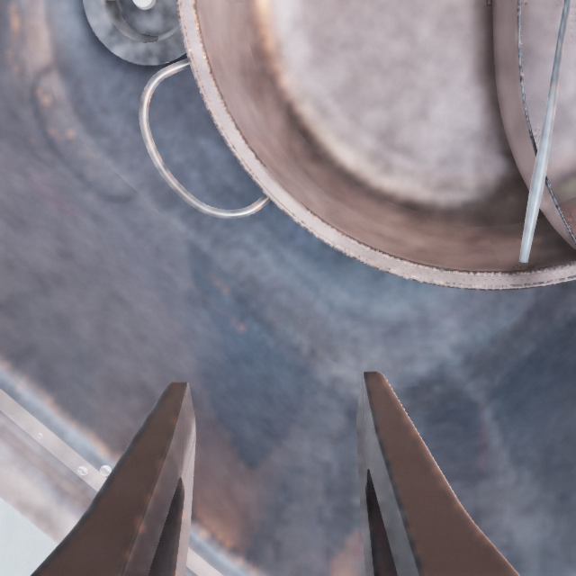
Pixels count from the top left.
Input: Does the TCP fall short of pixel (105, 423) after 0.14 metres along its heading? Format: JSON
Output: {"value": false}
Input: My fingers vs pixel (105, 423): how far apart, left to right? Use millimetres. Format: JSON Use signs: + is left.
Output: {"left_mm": 69}
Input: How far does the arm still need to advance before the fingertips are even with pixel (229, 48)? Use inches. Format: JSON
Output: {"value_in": 10.5}
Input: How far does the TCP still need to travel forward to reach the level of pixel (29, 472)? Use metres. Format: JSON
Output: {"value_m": 0.059}
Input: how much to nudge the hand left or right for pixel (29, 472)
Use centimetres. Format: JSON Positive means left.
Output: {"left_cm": 9.5}
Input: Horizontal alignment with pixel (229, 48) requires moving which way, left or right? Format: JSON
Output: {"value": "left"}
